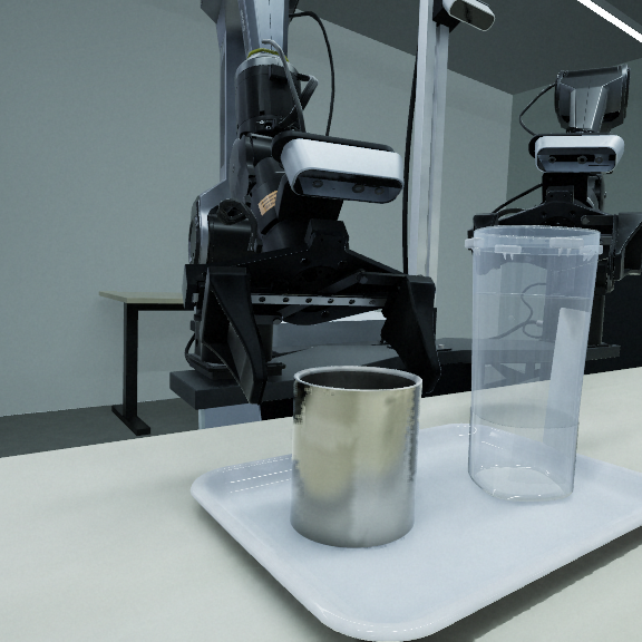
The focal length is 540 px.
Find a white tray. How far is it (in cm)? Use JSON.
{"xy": [424, 596], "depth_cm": 23.0}
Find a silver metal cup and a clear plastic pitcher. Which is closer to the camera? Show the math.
Silver metal cup: pixel (367, 451), depth ≈ 26.4 cm
Clear plastic pitcher: pixel (527, 454), depth ≈ 32.8 cm
Comparison: 26.4 < 32.8
Answer: silver metal cup
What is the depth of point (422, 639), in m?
0.207
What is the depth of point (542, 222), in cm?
50.1
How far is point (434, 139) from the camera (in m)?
0.755
